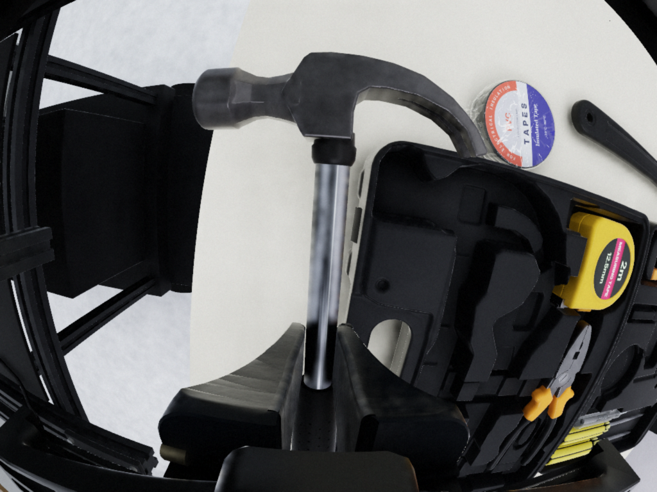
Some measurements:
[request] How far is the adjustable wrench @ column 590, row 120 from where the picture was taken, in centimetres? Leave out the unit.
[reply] 14.0
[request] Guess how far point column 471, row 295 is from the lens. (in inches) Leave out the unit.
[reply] 6.3
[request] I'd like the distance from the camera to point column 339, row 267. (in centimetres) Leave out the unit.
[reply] 10.3
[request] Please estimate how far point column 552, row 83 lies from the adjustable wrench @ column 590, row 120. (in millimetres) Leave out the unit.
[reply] 36
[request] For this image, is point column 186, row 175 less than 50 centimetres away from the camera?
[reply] no
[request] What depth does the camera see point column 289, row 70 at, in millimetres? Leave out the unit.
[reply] 151
